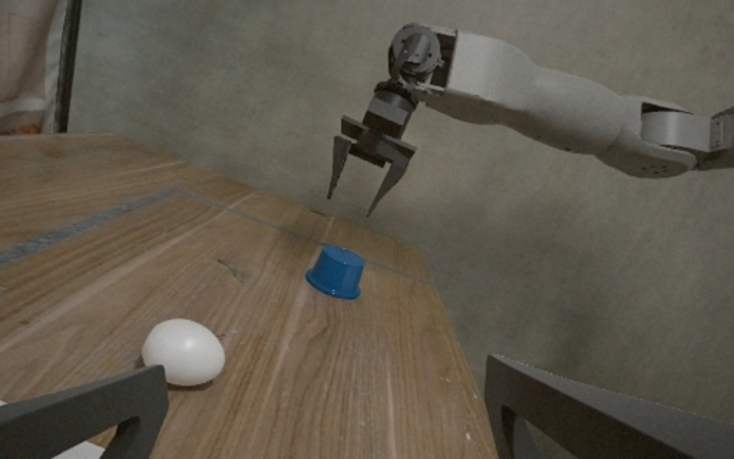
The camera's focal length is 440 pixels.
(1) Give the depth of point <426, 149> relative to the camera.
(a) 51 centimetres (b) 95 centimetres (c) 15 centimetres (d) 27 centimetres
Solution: (b) 95 centimetres
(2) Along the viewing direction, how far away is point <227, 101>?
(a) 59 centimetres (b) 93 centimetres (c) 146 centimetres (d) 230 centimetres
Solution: (b) 93 centimetres
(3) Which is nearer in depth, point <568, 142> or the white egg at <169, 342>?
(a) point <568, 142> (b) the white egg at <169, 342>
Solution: (b) the white egg at <169, 342>
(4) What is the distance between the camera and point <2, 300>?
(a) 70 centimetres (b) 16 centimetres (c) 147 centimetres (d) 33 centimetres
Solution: (d) 33 centimetres
